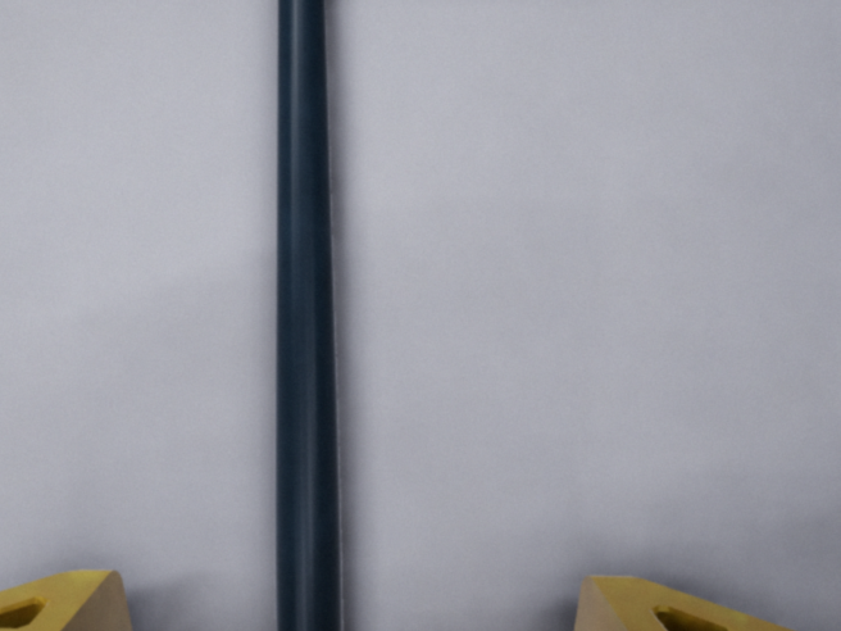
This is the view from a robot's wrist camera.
How far does the arm still need to advance before the fingertips are even with the spot at (446, 572)?
0.7 cm.
Check whether the end effector's approach axis comes within 2 cm of the spot at (23, 291).
Options: Yes | No
No
Tell me how much farther the gripper must advance to line up with the spot at (833, 393).
1.6 cm.
Estimate the left/right move needed to align the gripper with the spot at (446, 572).
Right: 1.1 cm.
Could you work out how far sideways the hand needs to shift to line up with the spot at (833, 393)?
Options: right: 5.3 cm | left: 5.3 cm
right: 5.3 cm
If the hand keeps moving straight where it points, how far until the fingertips are level with the spot at (23, 291)?
Options: 2.2 cm | 4.7 cm
2.2 cm
